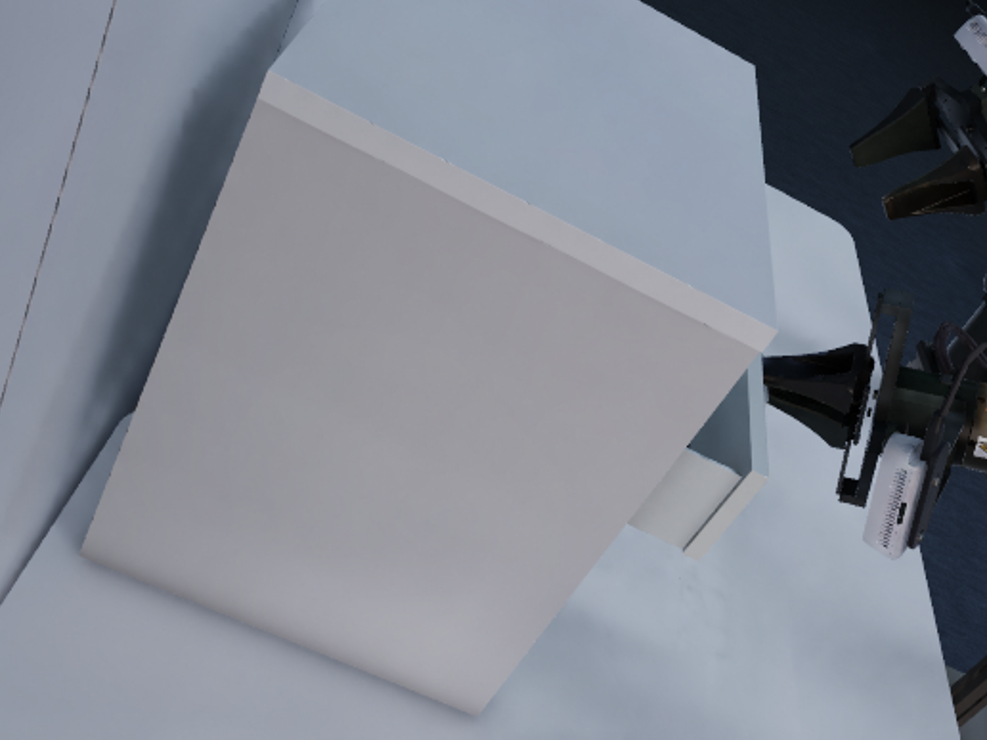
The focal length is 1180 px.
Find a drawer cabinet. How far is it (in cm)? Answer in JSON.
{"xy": [586, 299], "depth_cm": 56.9}
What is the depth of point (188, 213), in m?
0.715
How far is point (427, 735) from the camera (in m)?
0.726
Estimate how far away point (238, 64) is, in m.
0.640
